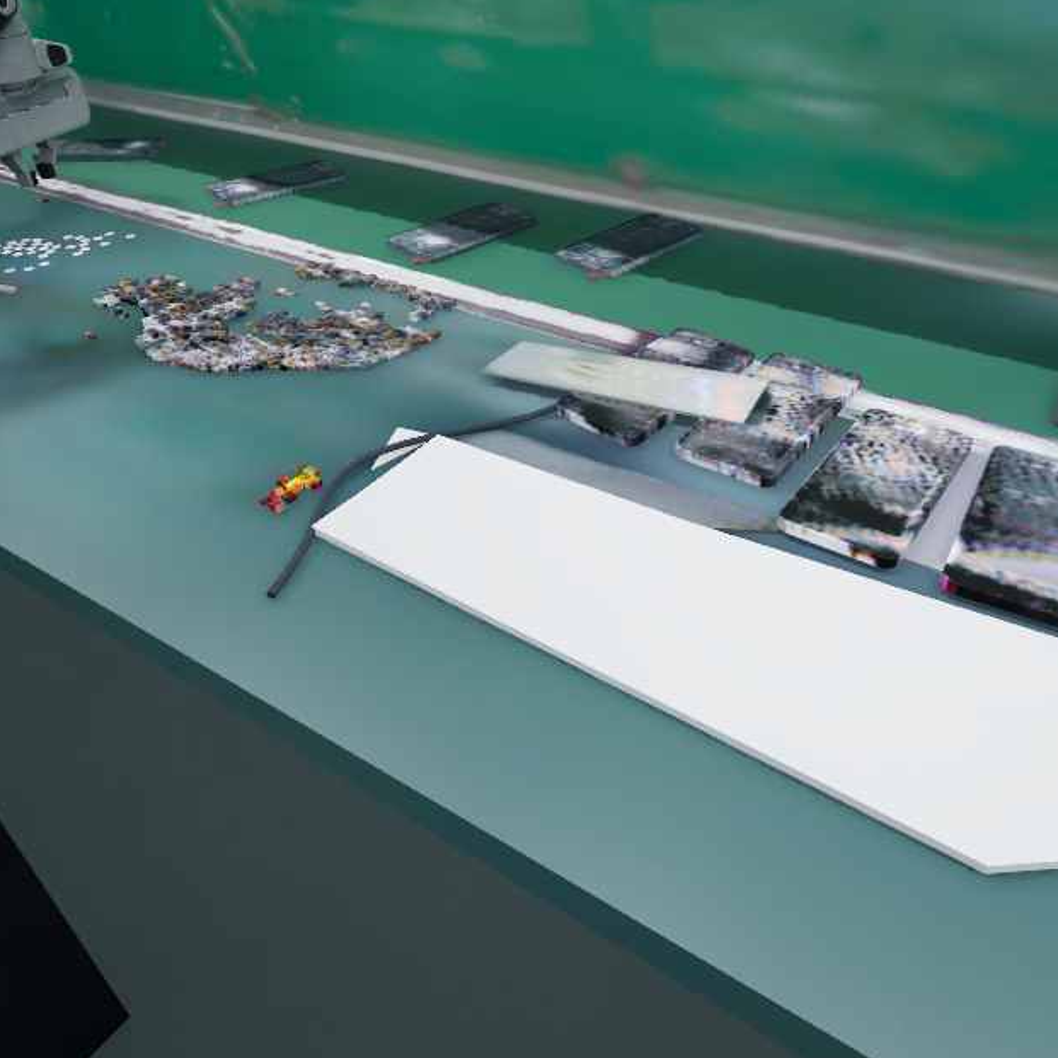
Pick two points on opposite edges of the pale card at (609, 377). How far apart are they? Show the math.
True size: about 22.3 cm
Edges: (496, 359), (756, 402)
Apparent size = sqrt((756 - 496)^2 + (402 - 359)^2) = 264 px
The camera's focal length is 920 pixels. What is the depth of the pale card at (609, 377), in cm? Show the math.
Depth = focal length * true size / apparent size = 920 * 22.3 / 264 = 77.7 cm
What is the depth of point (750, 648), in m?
0.52
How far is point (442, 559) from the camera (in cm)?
58.3
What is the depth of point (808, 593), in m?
0.55
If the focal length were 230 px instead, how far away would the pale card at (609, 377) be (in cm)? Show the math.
Depth = focal length * true size / apparent size = 230 * 22.3 / 264 = 19.4 cm
